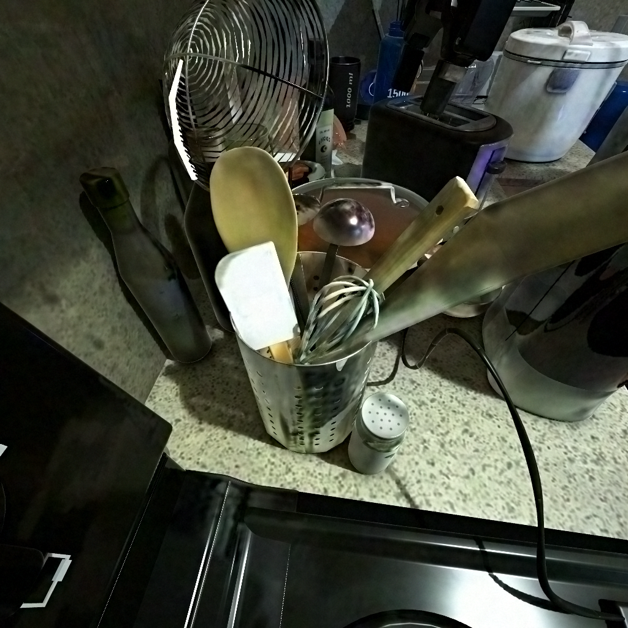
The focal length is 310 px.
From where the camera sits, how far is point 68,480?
4.57 inches

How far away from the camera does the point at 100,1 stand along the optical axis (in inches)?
10.52

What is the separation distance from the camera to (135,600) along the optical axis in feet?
0.648

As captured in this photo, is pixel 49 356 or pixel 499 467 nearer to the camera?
pixel 49 356

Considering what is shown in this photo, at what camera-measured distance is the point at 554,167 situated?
0.814 meters

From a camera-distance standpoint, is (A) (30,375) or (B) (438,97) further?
(B) (438,97)

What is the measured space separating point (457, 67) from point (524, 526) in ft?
1.364

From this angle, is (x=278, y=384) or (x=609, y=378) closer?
(x=278, y=384)

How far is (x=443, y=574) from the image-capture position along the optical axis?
0.235 m

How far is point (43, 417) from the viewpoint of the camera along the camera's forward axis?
0.358 ft

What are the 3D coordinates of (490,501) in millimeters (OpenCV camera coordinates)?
(178, 189, 309)

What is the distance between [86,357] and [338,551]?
10.88 inches

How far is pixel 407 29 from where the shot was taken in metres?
0.308

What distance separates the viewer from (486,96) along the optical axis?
953 millimetres

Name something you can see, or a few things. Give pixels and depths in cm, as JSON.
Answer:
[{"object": "whisk", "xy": [375, 298], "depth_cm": 20.5}, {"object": "white rice cooker", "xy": [570, 56], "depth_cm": 64.8}, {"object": "metal utensil holder", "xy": [351, 382], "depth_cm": 23.6}, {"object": "steel ladle", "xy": [346, 214], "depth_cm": 26.2}, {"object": "wire strainer", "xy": [192, 8], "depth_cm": 20.2}, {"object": "bottle", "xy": [165, 293], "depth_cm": 31.8}]

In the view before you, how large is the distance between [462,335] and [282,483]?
0.766 feet

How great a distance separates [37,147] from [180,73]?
0.394 feet

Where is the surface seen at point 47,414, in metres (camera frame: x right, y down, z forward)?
(-0.096, 0.036, 0.110)
